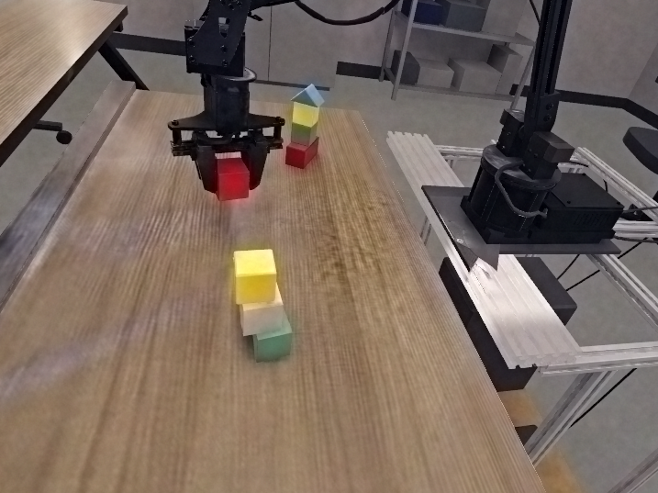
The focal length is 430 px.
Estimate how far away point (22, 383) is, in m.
0.308
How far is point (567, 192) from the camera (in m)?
0.561
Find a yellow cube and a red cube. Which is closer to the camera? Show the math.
Yellow cube: pixel (247, 265), depth ≈ 31.7 cm
Red cube: pixel (234, 182), depth ≈ 40.6 cm
Depths: 31.7 < 40.6
Closer to the camera: yellow cube
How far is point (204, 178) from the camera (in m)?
0.392
